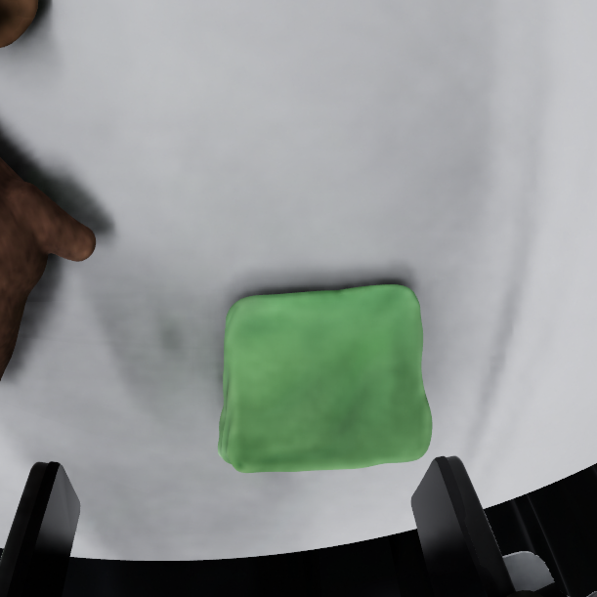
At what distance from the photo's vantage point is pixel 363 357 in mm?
164

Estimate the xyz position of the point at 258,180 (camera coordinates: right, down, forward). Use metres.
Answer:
(-0.013, -0.040, 0.150)

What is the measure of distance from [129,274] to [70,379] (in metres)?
0.07

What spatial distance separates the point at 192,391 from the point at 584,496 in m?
0.91

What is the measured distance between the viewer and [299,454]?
0.16 meters

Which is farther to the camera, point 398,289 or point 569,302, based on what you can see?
point 569,302

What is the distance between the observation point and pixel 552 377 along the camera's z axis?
0.24 metres

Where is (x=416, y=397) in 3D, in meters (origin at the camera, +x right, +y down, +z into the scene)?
(0.045, 0.037, 0.165)

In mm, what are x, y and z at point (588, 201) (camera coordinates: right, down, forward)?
(134, -37, 176)

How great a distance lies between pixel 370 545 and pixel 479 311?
3.964ft

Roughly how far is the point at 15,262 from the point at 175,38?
0.08 meters

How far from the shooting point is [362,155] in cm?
15.0

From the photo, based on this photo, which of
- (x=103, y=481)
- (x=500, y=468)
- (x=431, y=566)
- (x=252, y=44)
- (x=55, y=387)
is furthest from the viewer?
(x=500, y=468)

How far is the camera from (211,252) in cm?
16.4

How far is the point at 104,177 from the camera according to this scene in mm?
141

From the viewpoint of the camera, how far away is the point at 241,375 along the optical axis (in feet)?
0.52

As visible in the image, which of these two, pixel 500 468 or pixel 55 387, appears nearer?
pixel 55 387

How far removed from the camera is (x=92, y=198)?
145mm

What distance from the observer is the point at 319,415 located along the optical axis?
6.15 inches

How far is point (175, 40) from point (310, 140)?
5.5 centimetres

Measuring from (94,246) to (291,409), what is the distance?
8.7 centimetres

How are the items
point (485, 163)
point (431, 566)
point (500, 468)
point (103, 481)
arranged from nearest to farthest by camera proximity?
point (431, 566) → point (485, 163) → point (103, 481) → point (500, 468)

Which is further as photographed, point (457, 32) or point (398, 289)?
point (398, 289)
